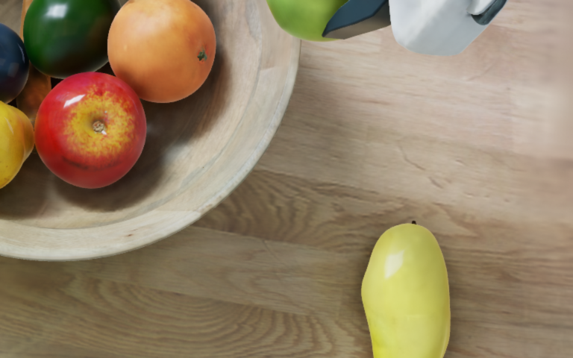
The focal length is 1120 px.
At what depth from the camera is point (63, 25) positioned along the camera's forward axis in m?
0.769

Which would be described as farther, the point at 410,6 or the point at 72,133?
the point at 72,133

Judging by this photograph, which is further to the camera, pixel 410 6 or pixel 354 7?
pixel 354 7

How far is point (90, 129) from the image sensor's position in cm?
74.1

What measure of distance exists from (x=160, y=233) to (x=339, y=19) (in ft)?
0.586

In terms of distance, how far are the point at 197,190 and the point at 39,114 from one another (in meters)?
0.119

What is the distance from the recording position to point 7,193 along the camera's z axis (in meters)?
0.773

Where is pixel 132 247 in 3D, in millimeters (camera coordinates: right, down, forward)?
(-97, 43, 706)

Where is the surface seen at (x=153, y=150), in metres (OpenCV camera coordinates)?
(-0.096, -0.021, 0.808)

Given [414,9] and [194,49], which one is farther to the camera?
[194,49]

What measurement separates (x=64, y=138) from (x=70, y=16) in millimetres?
92

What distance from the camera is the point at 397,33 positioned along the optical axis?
56.3 cm

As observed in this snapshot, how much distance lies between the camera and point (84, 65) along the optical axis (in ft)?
2.579

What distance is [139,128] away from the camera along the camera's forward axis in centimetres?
75.7

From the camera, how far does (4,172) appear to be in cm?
73.2

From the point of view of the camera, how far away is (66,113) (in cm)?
73.6

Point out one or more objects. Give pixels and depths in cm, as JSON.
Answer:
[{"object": "red apple", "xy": [99, 139], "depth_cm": 74.1}, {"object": "yellow mango", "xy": [419, 272], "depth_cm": 78.7}]

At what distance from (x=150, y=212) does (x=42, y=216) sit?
74 mm
